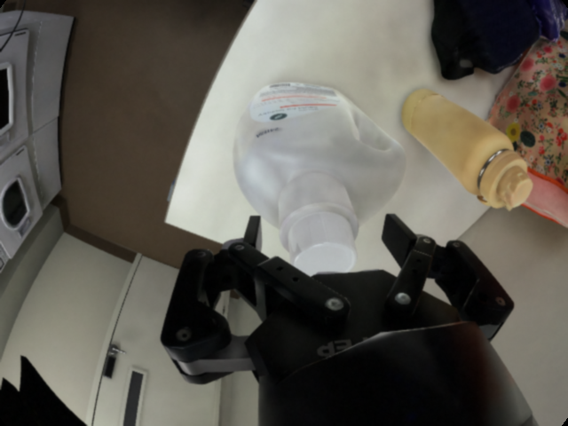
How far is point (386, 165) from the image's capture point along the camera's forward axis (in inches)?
7.82

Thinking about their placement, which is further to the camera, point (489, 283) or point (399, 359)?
point (489, 283)

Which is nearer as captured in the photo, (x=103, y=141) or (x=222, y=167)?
(x=222, y=167)

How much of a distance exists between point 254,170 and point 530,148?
0.44 m

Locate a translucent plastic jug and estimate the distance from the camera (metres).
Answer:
(323, 139), 0.197 metres

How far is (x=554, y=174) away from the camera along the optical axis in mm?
194

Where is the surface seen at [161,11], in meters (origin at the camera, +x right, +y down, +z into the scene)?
(-0.635, -1.042, 0.819)

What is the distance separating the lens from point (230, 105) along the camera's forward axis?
360 mm

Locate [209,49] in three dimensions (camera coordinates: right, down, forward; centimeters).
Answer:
(-38.1, -84.2, 100.2)

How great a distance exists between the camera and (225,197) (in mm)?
484

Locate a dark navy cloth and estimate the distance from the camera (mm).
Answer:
(483,29), 191 mm

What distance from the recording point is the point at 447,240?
1.981ft

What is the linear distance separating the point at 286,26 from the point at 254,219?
12.09 inches

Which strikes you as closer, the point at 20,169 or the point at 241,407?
the point at 20,169

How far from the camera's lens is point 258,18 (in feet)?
0.88

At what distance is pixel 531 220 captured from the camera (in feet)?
1.29

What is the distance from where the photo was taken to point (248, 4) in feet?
2.59

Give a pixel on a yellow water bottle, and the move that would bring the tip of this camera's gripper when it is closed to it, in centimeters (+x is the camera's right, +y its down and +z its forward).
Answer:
(490, 149), offset (20.3, -7.6, 2.0)

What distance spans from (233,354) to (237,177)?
0.609 feet

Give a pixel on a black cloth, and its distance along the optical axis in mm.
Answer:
[455,35], 235 mm

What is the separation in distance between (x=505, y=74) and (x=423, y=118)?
0.940ft
